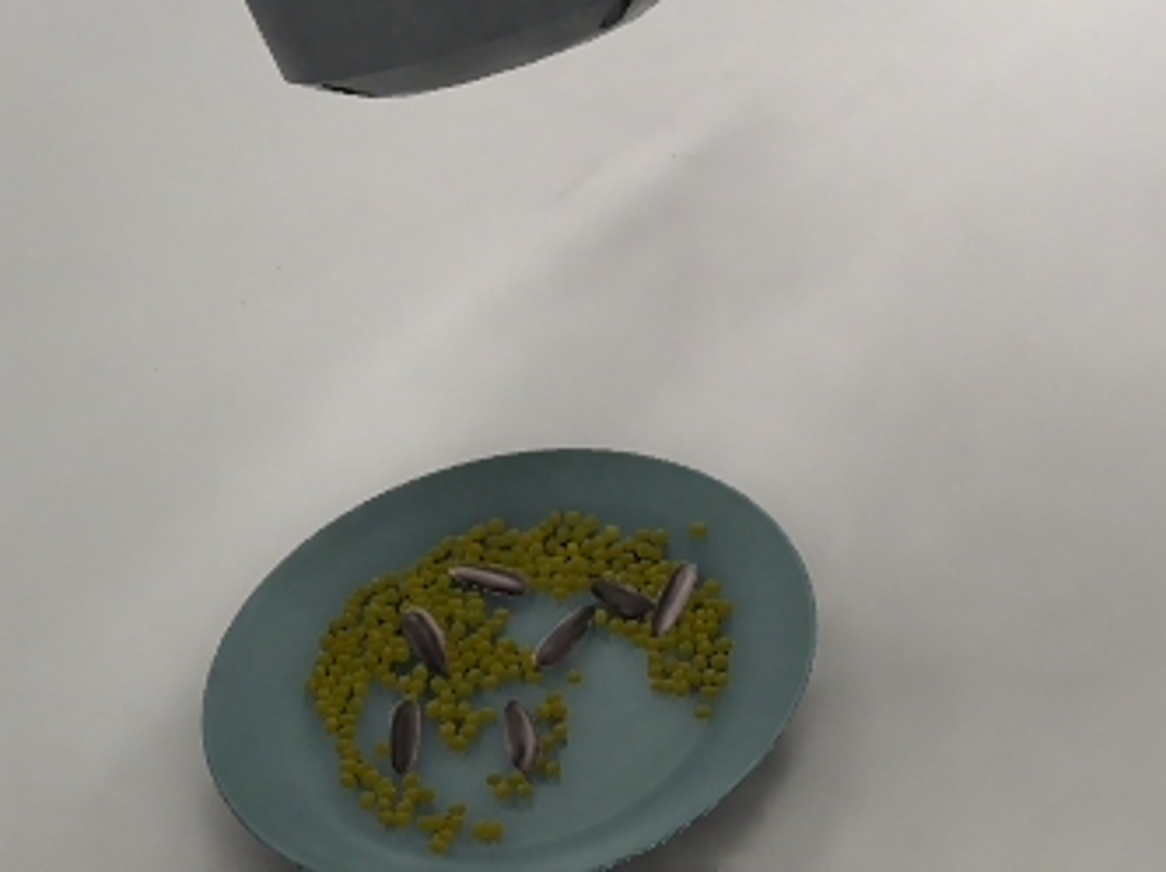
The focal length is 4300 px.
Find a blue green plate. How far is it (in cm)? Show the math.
Location: (267, 740)
Edges: (214, 660), (811, 660)
Apparent size = 811 − 214 = 597 px
True size ≈ 18.2 cm
Depth = focal length × true size ÷ apparent size = 4300 × 18.2 ÷ 597 = 131.1 cm
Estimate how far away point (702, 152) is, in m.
1.50
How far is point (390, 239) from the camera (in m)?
1.48
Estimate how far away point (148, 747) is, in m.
1.29
